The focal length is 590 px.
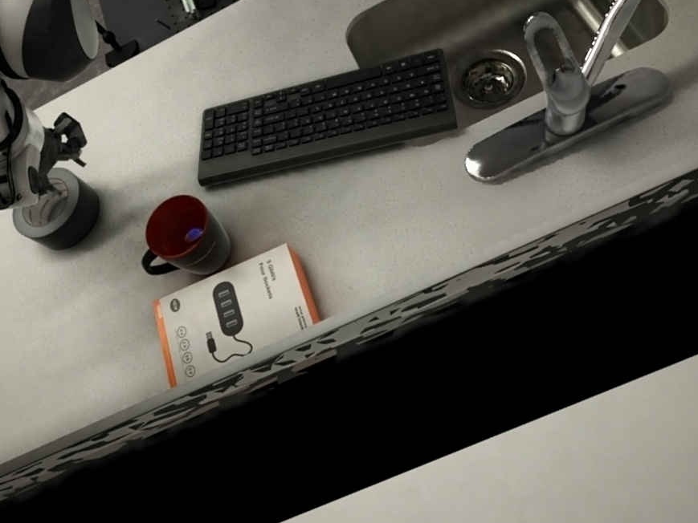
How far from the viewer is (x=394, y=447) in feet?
4.92

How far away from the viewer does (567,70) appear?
644 millimetres

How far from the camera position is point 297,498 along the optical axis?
151.4 cm

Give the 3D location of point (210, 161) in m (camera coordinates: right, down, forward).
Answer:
(-0.200, -0.144, 0.846)

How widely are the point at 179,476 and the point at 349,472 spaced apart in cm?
52.2

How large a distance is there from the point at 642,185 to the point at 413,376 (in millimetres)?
1038

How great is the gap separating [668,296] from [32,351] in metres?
1.38

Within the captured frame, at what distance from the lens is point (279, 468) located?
4.645 feet

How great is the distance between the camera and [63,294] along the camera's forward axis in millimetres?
851

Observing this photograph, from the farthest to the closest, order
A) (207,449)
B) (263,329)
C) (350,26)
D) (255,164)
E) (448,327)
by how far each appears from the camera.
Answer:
(448,327), (207,449), (350,26), (255,164), (263,329)

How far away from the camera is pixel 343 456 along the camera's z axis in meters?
1.52

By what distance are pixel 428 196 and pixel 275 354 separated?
28.8 cm

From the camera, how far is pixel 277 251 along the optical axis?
2.416 ft

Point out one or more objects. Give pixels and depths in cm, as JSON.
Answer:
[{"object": "sink", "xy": [499, 79], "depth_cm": 100.7}, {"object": "mug", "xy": [173, 211], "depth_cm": 77.4}, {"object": "black keyboard", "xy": [230, 152], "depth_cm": 83.9}]

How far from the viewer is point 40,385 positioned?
2.641ft

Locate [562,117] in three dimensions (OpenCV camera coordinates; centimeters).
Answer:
(24.4, -16.5, 69.0)

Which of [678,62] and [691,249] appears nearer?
[678,62]

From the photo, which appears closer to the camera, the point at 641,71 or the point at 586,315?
the point at 641,71
